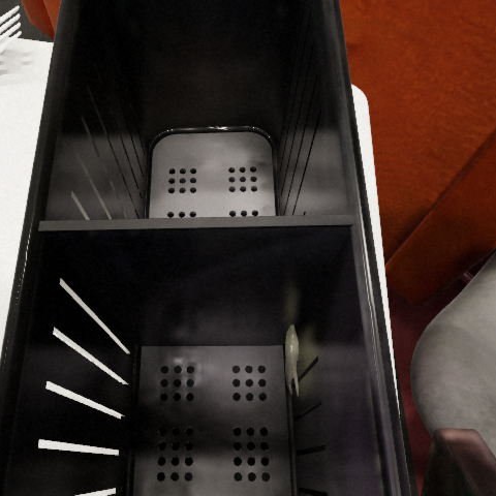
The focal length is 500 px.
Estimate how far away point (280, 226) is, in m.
0.09
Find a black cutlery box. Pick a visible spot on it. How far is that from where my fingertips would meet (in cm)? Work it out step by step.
Where the fingertips would meet: at (209, 420), depth ≈ 10.6 cm
Black cutlery box: at (92, 224), depth ≈ 9.0 cm
Ahead = object depth − fingertip depth = 9.0 − 10.6 = -1.6 cm
Right of the fingertips ≈ -2.1 cm
Down from the fingertips ≈ -4.1 cm
Straight-line distance = √(ahead² + right² + down²) = √((-1.6)² + (-2.1)² + (-4.1)²) = 4.9 cm
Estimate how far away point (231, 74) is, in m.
0.18
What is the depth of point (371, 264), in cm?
8.4
